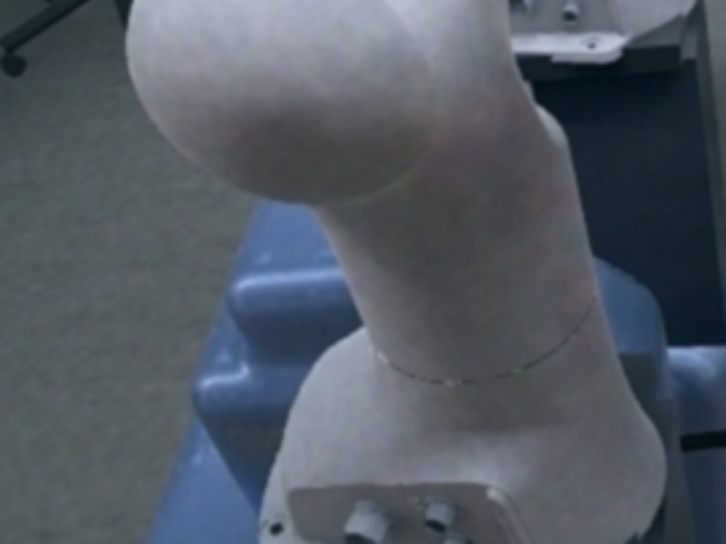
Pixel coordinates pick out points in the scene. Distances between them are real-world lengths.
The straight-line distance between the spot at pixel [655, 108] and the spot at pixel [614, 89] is 3.8 centimetres.
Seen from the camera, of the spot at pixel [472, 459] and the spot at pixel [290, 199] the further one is the spot at pixel [472, 459].
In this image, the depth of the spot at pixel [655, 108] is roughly 95.8 centimetres.
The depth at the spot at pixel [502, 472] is 53.0 centimetres.
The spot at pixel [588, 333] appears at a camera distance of 52.0 centimetres.
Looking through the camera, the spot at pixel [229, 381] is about 85.9 centimetres away.
